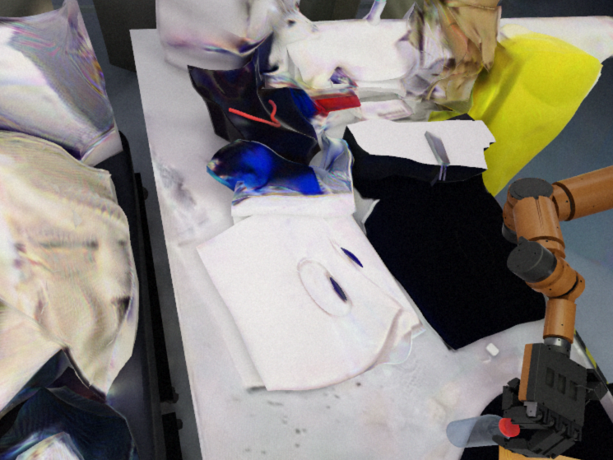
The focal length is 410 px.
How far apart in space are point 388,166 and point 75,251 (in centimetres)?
107.8

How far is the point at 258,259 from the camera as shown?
122.9 centimetres

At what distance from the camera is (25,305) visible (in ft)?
3.121

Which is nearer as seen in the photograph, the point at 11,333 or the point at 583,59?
the point at 11,333

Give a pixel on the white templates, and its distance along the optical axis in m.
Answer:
(328,333), 1.162 m

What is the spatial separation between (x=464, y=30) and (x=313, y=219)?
905 mm

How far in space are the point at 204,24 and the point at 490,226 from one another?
3.966ft

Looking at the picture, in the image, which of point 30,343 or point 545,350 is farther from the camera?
point 30,343

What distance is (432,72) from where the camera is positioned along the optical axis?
170.2 cm

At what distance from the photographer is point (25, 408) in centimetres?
91.0

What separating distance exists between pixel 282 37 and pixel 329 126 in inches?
14.26

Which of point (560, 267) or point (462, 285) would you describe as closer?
point (560, 267)

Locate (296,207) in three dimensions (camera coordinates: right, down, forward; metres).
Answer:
(-0.040, -0.069, 1.318)

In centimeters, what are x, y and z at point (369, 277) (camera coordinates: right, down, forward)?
(19.0, 15.2, 130.2)

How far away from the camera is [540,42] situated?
1729 millimetres

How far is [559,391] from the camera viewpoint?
83.9 centimetres

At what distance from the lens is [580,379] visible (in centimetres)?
86.1

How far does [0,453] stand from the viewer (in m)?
0.869
